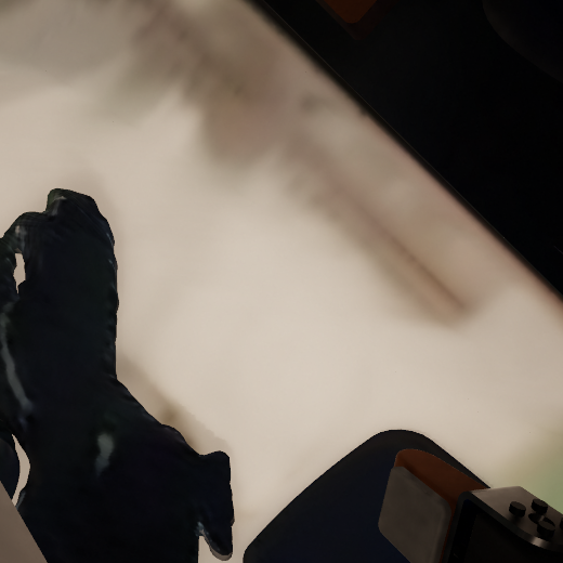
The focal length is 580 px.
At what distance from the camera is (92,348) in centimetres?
26.4

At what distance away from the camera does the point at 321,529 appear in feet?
0.939

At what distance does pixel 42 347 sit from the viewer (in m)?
0.257

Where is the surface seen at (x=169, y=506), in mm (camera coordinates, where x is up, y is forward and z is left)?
(-106, 274, 53)

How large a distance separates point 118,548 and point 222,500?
0.058 meters

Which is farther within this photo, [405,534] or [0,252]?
[0,252]

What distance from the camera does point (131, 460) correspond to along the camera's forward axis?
0.869ft

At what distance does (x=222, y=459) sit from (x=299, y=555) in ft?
0.214

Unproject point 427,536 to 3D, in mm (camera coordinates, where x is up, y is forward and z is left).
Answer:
(-72, 165, -41)

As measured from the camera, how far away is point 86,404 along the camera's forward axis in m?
0.266

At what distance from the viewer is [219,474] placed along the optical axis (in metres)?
0.278

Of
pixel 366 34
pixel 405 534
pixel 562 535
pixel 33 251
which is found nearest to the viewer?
pixel 562 535

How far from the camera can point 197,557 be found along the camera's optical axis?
0.304m

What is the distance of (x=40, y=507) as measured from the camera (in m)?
0.286

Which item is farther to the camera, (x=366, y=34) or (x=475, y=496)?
(x=366, y=34)

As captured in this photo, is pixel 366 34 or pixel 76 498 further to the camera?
pixel 366 34

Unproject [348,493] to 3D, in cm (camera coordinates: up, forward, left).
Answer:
(-10.0, 27.8, -3.1)

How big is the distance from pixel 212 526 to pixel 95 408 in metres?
0.084

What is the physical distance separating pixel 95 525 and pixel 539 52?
0.755m

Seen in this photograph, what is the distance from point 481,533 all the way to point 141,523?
183mm

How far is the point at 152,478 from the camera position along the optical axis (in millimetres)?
265

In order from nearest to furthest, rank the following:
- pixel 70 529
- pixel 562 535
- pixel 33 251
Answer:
pixel 562 535, pixel 33 251, pixel 70 529

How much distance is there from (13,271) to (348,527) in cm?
20.4
